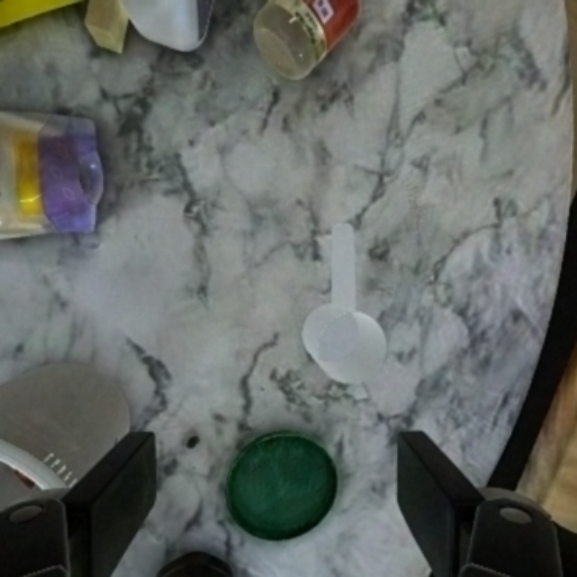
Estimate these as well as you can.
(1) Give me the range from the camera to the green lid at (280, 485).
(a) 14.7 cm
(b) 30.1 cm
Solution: (b) 30.1 cm
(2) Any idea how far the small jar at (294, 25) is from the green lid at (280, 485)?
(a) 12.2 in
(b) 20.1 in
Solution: (a) 12.2 in
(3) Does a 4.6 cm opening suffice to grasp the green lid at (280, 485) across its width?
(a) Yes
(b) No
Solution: (b) No
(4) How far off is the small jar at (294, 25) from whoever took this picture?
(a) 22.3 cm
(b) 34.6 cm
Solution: (a) 22.3 cm
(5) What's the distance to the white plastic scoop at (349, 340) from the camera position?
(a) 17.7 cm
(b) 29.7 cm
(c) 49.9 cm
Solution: (b) 29.7 cm
